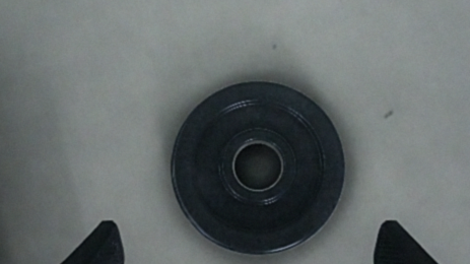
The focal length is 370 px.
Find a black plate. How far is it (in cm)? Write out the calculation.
Pixel: (303, 159)
Edges: (170, 168), (345, 168)
Span in the image = 345 - 170 = 175 px
True span ≈ 9.0 cm
Distance = focal length · true span / span in the image = 370 · 9.0 / 175 = 19.0 cm
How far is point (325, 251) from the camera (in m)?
0.201
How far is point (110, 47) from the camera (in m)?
0.214
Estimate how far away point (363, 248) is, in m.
0.201
